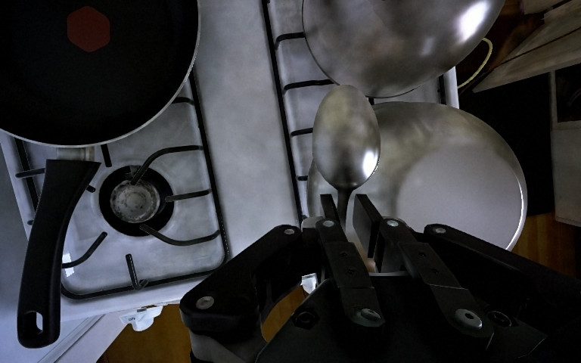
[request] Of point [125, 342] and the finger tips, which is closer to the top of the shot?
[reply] The finger tips are closer to the top edge than point [125, 342].
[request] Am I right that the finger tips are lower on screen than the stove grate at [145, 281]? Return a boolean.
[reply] False.
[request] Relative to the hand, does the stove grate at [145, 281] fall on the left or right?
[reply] I'm going with left.
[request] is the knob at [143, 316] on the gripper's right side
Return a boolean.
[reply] False
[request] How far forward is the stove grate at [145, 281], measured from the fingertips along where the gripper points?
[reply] Around 0.141 m to go.
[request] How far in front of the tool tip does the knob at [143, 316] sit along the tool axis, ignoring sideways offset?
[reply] I'd say 0.164 m.
